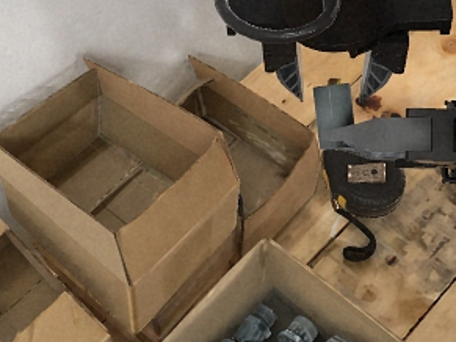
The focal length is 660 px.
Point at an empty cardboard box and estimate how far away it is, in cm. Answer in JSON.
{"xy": [90, 171], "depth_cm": 63.2}
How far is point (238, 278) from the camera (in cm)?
57.0
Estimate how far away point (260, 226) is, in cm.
64.2
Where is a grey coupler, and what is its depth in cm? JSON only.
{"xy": [339, 109], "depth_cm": 49.1}
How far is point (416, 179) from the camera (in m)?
0.706
